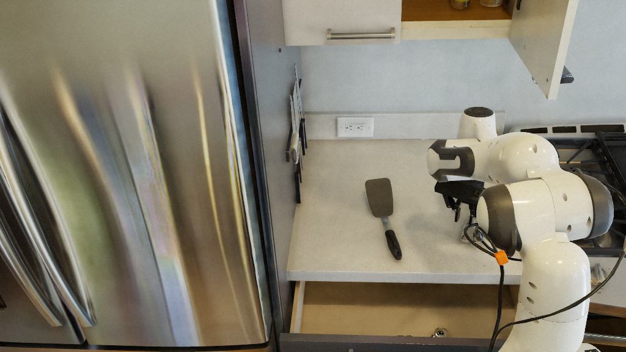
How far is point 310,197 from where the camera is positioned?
1.86 meters

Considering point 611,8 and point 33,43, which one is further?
point 611,8

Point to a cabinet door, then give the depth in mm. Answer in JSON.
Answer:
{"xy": [542, 35], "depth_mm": 1307}

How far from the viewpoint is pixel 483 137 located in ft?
4.52

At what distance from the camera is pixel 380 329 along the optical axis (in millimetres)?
1675

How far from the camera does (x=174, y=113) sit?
1.07m

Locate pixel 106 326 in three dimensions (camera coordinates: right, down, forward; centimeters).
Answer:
(-49.4, 35.9, 144.0)

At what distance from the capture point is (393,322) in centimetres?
169.1

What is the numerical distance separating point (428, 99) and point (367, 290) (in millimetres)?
673

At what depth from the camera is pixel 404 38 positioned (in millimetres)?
1559

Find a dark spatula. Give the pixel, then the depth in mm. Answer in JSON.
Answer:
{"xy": [382, 200], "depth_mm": 1786}

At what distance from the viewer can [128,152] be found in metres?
1.12

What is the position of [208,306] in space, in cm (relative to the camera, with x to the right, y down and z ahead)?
(-23.9, 30.0, 138.1)

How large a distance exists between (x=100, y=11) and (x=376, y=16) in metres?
0.75

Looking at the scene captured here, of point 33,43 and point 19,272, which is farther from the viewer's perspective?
point 19,272

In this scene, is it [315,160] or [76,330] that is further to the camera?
[315,160]

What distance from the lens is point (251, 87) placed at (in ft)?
3.76

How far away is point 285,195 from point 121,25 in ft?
2.40

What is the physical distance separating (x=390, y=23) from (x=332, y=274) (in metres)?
0.67
